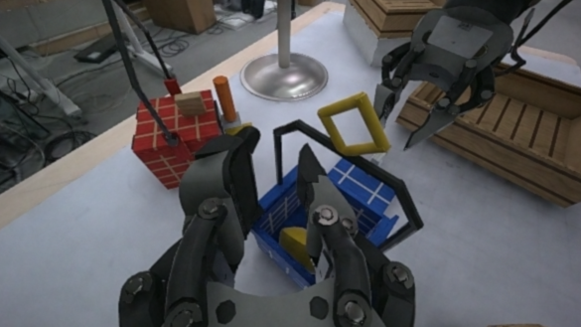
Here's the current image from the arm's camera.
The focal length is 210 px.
Does the gap between the lens and the steel stand at [260, 78] exceed 0.64 m?
No.
I'm checking: the peg at [228, 102] further than 0.11 m from the camera?
Yes.
Work out which of the red basket at [163, 133] and the surface at [530, 110] is closer to the camera.
The red basket at [163, 133].
Taking the surface at [287, 80] as the closer one, how much farther is the white box at [366, 47]?
0.054 m.
How far would I have to move to get from the white box at [366, 47] to the blue basket at [377, 229] in a straight line?
0.365 m.
Can you tell how far the blue basket at [377, 229] is from the camera?
0.135 m.
Please tell me the depth of the surface at [200, 280] as seen from the camera.
0.060 m.
Where along the depth axis is the surface at [374, 213], counting from the camera?
0.152 m.
